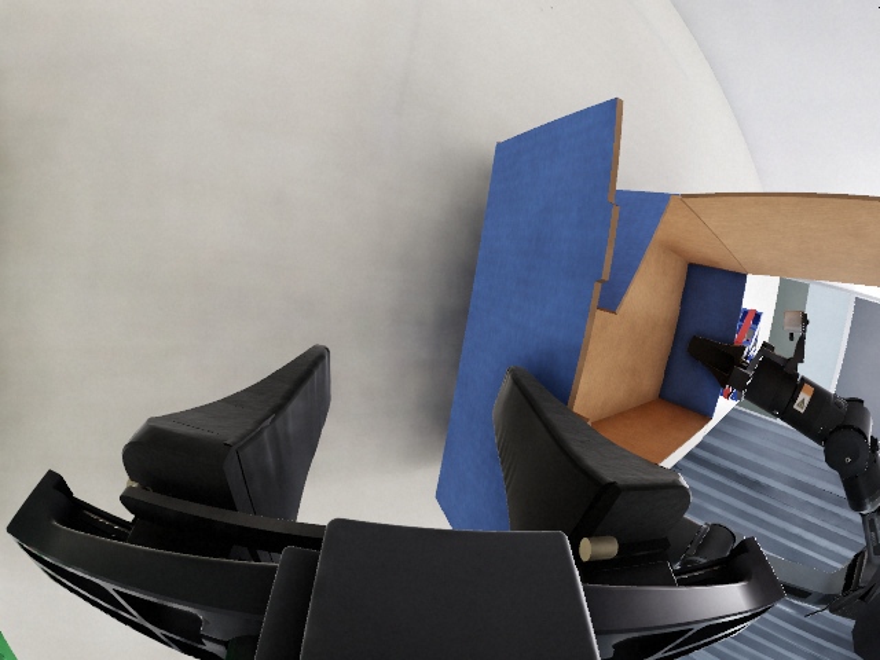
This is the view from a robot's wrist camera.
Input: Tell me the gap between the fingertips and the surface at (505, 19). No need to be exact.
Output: Around 21 centimetres to the surface at (505, 19).
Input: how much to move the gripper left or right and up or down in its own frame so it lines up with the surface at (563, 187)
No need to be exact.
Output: Move the gripper 5 centimetres right and 6 centimetres up.
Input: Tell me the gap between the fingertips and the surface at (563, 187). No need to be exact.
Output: Around 8 centimetres to the surface at (563, 187).
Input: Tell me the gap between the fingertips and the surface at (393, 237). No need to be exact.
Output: Around 8 centimetres to the surface at (393, 237).
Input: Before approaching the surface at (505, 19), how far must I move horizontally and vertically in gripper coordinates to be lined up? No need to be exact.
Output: To center the surface at (505, 19) on the tool axis, the gripper moves 5 centimetres right and 15 centimetres up.
